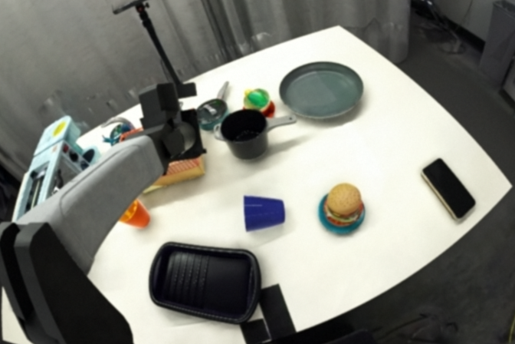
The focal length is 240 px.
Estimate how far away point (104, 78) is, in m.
1.206
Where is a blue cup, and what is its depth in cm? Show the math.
Position in the image: (273, 213)
Edge pixels: (243, 213), (285, 213)
Size in the image = 285 − 243 = 42 px
True size ≈ 8.1 cm
Distance = focal length × true size / size in the image = 240 × 8.1 / 42 = 46.3 cm
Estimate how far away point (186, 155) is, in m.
0.476
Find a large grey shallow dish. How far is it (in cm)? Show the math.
Position in the image: (313, 87)
Edge pixels: (279, 90), (363, 90)
Size in the image = 363 − 279 = 84 px
True size ≈ 25.0 cm
Distance = focal length × true size / size in the image = 240 × 25.0 / 84 = 71.4 cm
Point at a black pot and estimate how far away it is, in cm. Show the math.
Position in the image: (254, 131)
Edge pixels: (238, 109), (268, 141)
Size in the image = √((268 − 238)² + (141 − 109)²) = 44 px
True size ≈ 11.3 cm
Distance = focal length × true size / size in the image = 240 × 11.3 / 44 = 61.6 cm
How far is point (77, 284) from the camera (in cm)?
10.1
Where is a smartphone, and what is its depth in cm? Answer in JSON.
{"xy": [445, 190], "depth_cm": 42.2}
